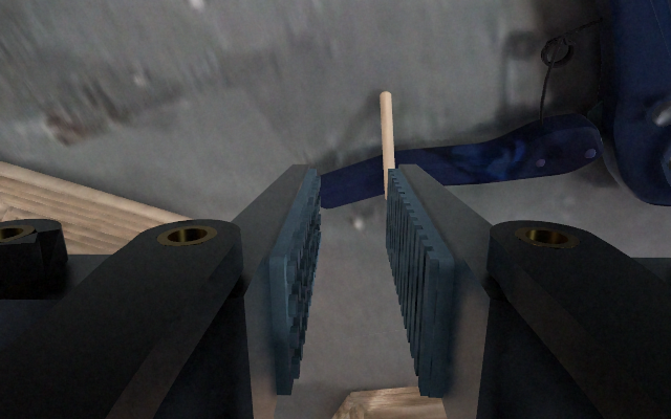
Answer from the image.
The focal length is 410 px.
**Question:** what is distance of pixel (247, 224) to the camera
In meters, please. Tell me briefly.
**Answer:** 0.063 metres or so.

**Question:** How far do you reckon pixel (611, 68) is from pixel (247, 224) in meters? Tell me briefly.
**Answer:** Somewhere around 0.158 metres.

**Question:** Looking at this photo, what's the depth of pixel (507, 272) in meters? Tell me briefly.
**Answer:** It's 0.038 metres away.

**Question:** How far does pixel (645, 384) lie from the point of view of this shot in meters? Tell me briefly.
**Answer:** 0.022 metres.

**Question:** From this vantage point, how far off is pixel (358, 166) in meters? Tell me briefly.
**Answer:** Its depth is about 0.184 metres.

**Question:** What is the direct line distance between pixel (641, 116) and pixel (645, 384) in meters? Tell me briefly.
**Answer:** That's roughly 0.176 metres.

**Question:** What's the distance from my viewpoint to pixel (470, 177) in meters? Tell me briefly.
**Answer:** It's about 0.175 metres away.

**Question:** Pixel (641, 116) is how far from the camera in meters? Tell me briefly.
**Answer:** Approximately 0.159 metres.

